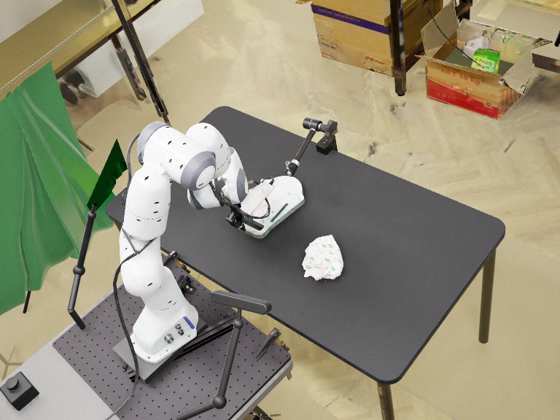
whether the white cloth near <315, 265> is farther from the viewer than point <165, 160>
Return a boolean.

true

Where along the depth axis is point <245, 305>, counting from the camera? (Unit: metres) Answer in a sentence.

Point <245, 305> sits about 1.80 metres away.

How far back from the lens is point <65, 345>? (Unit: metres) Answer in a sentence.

I'd say 2.25 metres.

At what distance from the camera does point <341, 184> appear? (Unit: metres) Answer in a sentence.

I'd say 2.50 metres.

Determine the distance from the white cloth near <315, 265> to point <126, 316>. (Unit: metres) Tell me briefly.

Best guess: 0.64 metres.

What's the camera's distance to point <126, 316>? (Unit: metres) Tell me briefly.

Looks like 2.28 metres.

